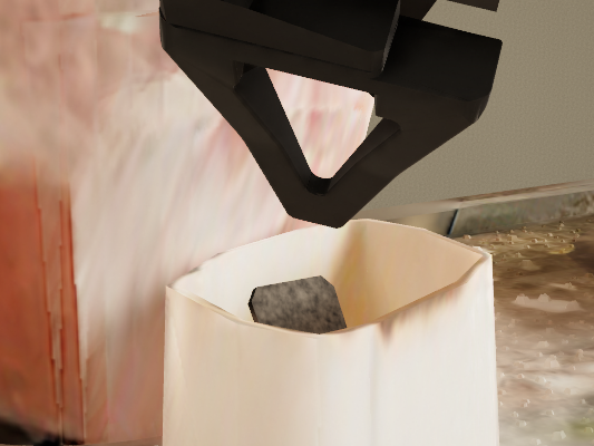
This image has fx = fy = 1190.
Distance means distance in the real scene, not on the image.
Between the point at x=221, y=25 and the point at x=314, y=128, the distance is 0.202m.
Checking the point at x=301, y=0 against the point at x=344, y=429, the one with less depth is the point at x=301, y=0.
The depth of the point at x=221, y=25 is 0.230m.
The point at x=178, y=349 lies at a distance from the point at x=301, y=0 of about 0.105m.
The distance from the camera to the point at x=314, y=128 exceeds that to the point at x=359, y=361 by 0.150m.
